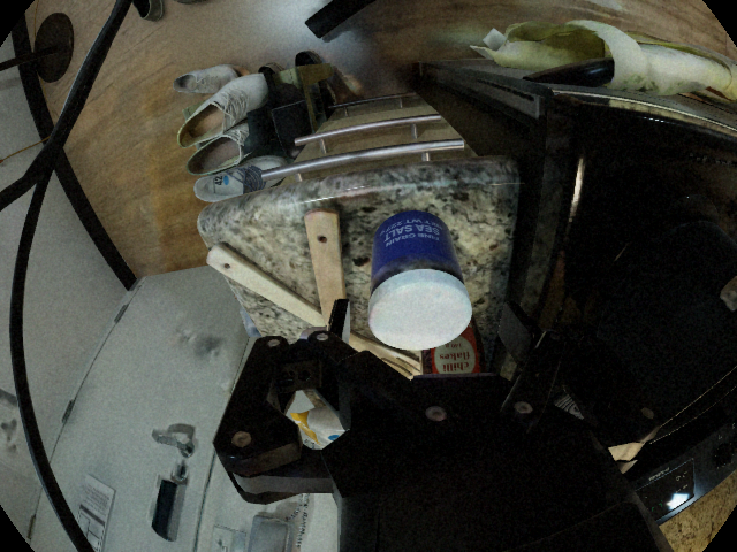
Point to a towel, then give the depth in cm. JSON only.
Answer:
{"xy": [562, 37], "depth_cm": 18.3}

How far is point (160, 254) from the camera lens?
1.348 metres

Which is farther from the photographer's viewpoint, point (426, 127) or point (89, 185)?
point (89, 185)

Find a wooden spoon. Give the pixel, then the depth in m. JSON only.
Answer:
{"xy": [245, 270], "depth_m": 0.253}

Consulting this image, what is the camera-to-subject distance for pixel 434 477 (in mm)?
58

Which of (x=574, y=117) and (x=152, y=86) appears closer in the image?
(x=574, y=117)

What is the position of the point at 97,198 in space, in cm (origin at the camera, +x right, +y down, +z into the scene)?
(-145.4, -41.7, 109.6)

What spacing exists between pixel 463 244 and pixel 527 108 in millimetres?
123

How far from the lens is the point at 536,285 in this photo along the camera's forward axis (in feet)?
0.678

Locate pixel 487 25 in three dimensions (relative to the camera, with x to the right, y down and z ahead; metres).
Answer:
(0.387, -0.814, 0.675)

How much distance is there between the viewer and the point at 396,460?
6.3cm

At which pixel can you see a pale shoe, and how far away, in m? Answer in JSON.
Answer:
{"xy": [227, 147], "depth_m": 0.554}

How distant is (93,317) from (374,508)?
1830mm

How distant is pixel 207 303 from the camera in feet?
3.728

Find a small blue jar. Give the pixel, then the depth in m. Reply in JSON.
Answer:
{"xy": [408, 250], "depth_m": 0.185}

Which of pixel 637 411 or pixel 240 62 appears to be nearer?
pixel 637 411

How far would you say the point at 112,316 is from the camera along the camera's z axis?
4.021 feet

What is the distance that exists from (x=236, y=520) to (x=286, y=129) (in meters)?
0.866

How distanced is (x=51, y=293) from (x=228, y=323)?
1.023m

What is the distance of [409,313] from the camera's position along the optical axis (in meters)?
0.177

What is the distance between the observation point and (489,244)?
24.0 centimetres
